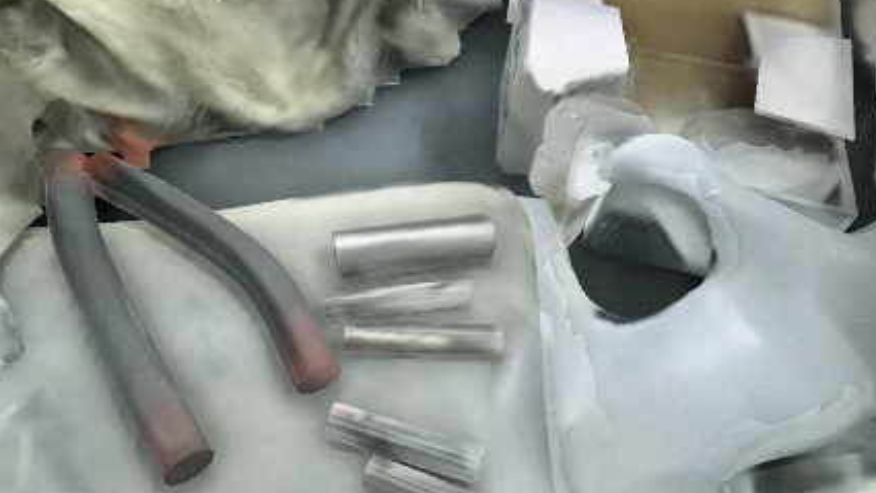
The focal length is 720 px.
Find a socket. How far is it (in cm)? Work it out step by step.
Position in the image: (473, 339)
Opposite edges: (344, 335), (504, 339)
Span in pixels = sqrt((504 - 344)^2 + (339 - 335)^2) = 160 px
True span ≈ 4.5 cm
Distance from the camera = focal length * true span / span in pixels = 720 * 4.5 / 160 = 20.2 cm
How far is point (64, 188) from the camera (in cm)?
22.0
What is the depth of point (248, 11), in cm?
25.5
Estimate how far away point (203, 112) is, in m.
0.25
